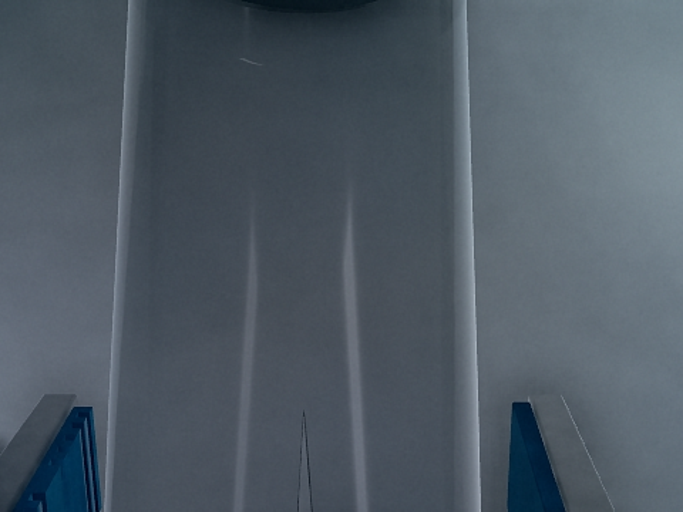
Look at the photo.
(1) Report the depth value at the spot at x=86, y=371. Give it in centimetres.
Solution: 21.6 cm
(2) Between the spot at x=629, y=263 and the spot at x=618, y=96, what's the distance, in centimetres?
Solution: 3.8 cm
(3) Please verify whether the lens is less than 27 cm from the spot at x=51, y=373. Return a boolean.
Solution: true
